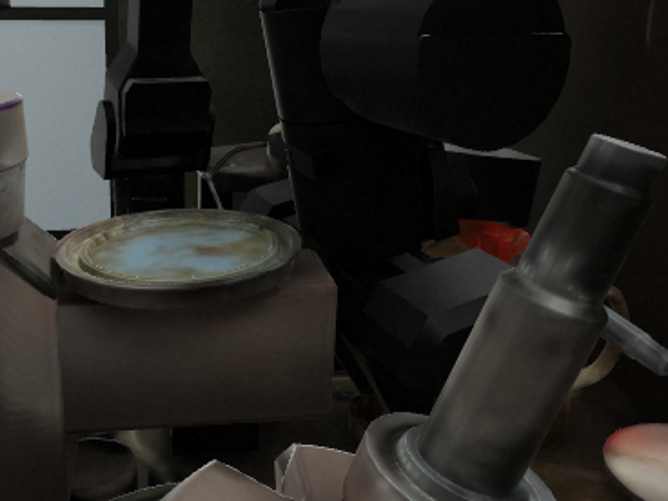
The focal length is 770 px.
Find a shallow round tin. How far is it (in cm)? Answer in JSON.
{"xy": [104, 262], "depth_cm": 27.7}
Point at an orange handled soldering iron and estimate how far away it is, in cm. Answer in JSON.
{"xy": [616, 325], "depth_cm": 28.5}
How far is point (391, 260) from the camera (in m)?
0.319
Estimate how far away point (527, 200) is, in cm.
34.5
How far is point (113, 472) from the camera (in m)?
0.318
